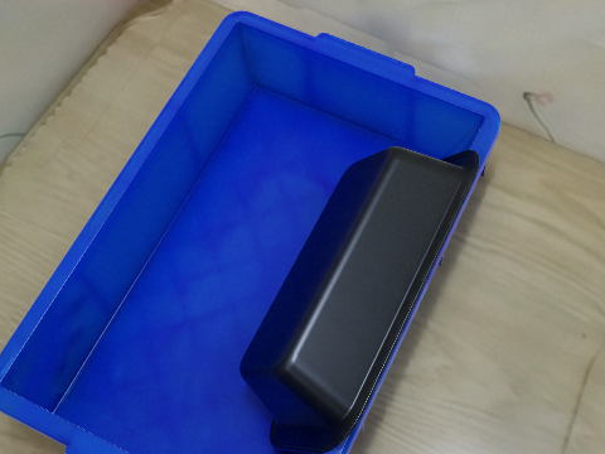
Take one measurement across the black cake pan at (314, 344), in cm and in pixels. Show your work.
Physical size ≈ 23.9 cm
Edge pixels: (273, 447), (414, 151)
Size in pixels = √((414 − 273)² + (447 − 151)²) = 328 px
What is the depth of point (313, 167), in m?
0.808
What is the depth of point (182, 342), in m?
0.739
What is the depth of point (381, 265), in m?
0.644
